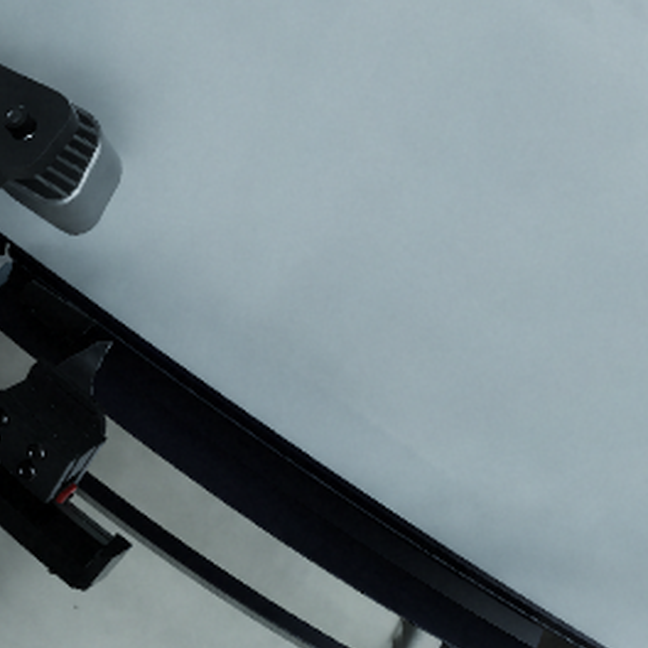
Input: Quick one: depth of the surface at <501, 398>? Give it in cm.
Output: about 15.3 cm
Input: Say which is more distant from the camera: the surface at <158, 504> or the surface at <13, 312>.
Output: the surface at <158, 504>
Input: Depth of the surface at <254, 192> from the viewer? Give it in cm.
Output: about 13.9 cm
